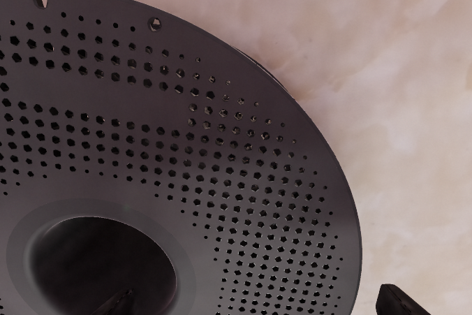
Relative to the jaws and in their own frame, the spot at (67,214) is 6.6 cm to the left, 3.4 cm up and 0.9 cm forward.
